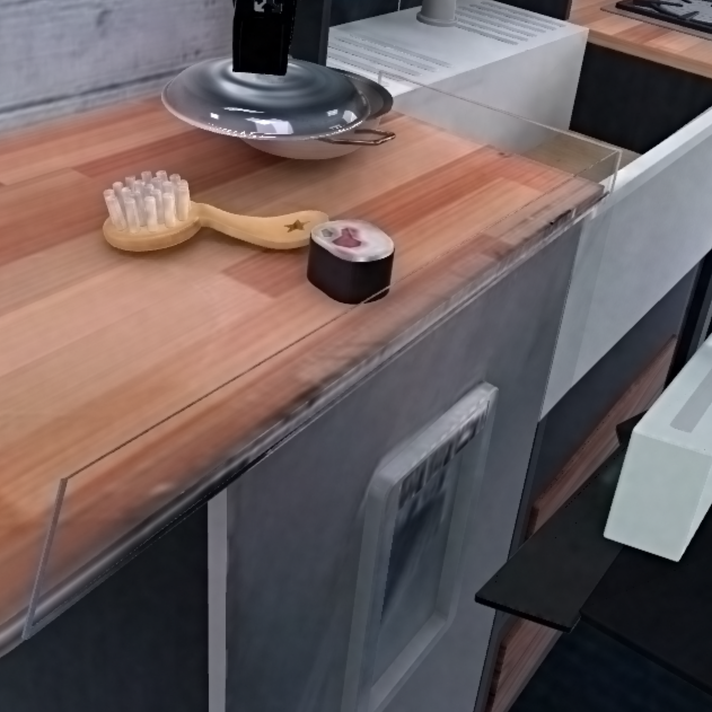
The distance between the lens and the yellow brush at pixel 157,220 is 0.394 meters.
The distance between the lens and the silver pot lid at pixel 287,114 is 0.394 meters.
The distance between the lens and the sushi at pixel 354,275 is 0.376 meters.
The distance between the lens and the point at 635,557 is 0.275 meters.
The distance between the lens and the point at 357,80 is 0.526 meters.
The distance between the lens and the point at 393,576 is 0.480 meters.
